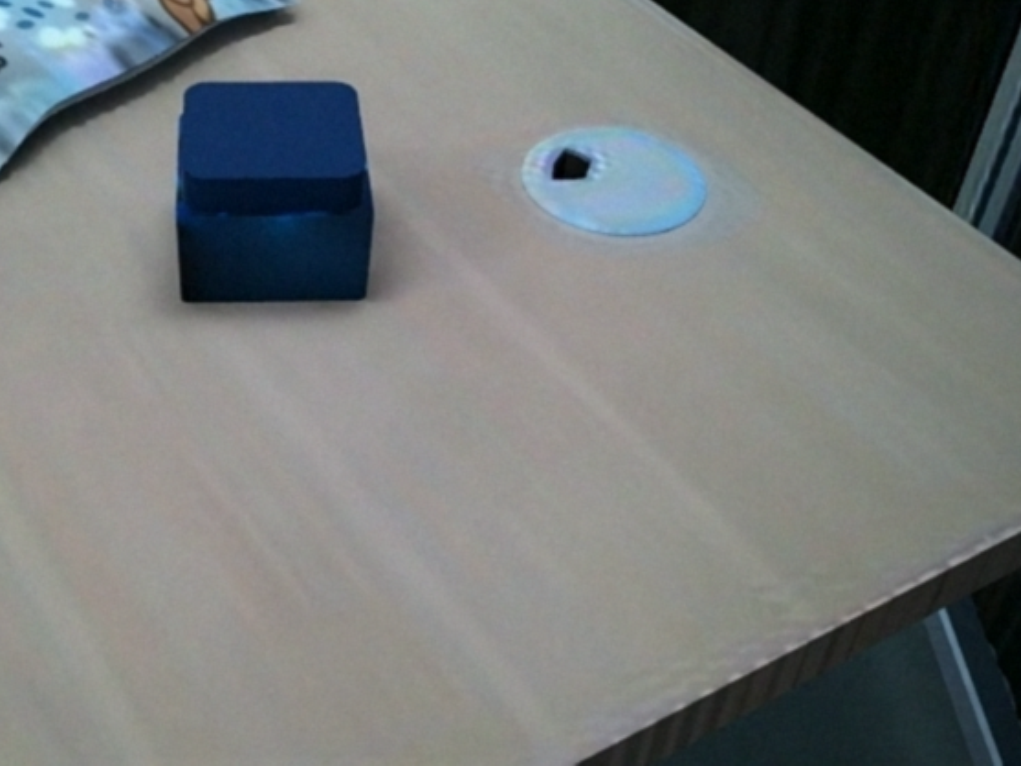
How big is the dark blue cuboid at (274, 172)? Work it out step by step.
Actual span: about 7.8 cm
Opposite edges: (274, 80), (274, 302)
Span in pixels = 302 - 80 = 222 px
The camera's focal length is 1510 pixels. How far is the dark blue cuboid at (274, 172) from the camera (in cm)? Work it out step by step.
Distance from the camera = focal length * actual span / span in pixels = 1510 * 7.8 / 222 = 53.1 cm
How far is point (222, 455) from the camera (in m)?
0.459
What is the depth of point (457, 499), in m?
0.449
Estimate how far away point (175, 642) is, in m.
0.406
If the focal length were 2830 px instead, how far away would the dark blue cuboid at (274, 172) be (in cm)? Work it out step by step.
Distance from the camera = focal length * actual span / span in pixels = 2830 * 7.8 / 222 = 99.4 cm
